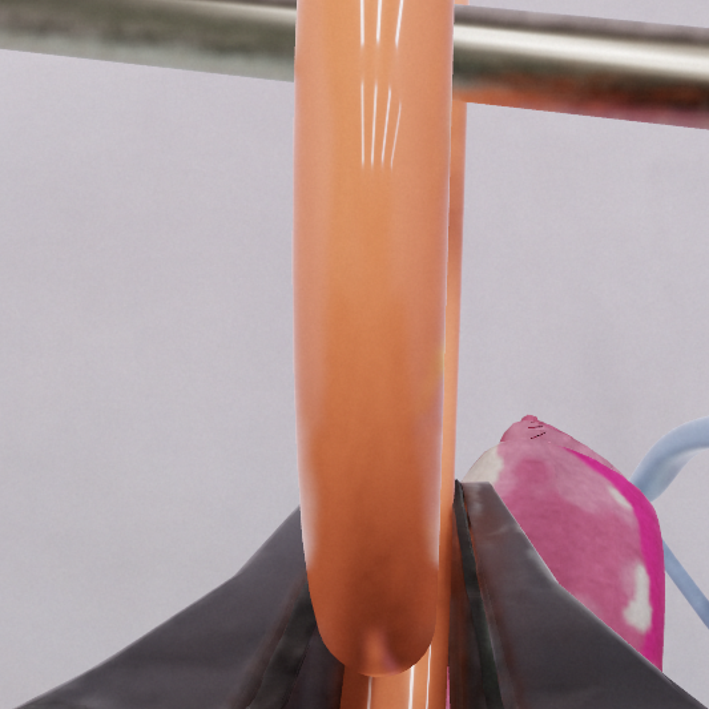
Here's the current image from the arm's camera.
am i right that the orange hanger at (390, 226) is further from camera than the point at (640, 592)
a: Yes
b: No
b: No
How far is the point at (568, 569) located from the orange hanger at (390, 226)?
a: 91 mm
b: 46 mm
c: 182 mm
c: 182 mm
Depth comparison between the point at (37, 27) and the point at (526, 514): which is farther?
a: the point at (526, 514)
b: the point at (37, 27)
a: the point at (526, 514)
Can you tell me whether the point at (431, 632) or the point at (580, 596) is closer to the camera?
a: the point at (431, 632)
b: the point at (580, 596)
a: the point at (431, 632)
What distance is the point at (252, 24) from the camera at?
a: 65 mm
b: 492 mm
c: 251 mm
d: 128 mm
d: 128 mm
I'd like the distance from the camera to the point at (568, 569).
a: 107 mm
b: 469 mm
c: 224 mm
c: 224 mm
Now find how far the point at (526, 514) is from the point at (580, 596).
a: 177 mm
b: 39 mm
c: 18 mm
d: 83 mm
c: 18 mm
